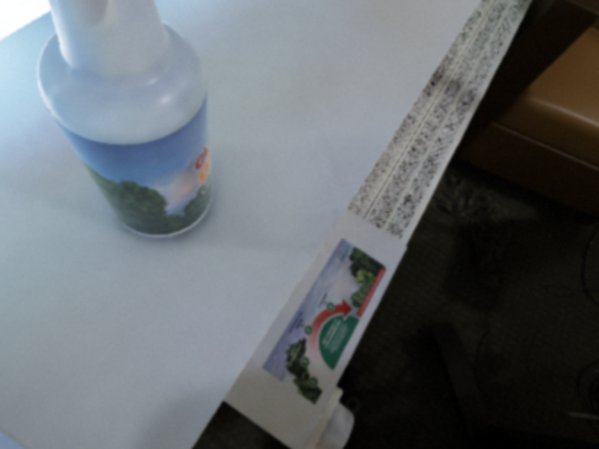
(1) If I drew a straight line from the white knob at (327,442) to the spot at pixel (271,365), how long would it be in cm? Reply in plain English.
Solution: 11.1 cm or so.
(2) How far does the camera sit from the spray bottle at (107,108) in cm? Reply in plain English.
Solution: The depth is 18.2 cm.
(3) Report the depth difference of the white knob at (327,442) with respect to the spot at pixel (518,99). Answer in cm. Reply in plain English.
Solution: My estimate is -56.6 cm.
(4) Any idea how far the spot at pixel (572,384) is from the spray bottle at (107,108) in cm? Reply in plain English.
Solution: 149.3 cm
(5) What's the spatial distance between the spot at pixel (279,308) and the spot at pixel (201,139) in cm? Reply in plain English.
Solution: Estimated: 15.8 cm.
